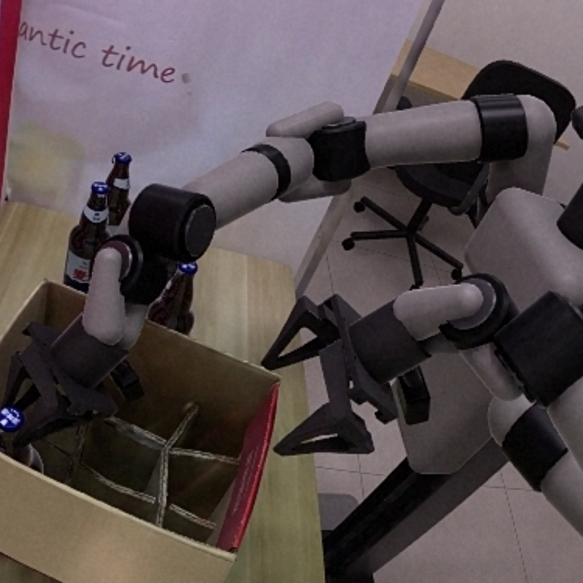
### Which is closer to where the photo was taken from, the spot at <246, 579> or the spot at <373, 409>?
The spot at <246, 579>

### Work out how far the spot at <44, 404> is from the camera's viewpoint.
0.492m

### distance the spot at <246, 579> and the spot at <111, 523>
0.342m

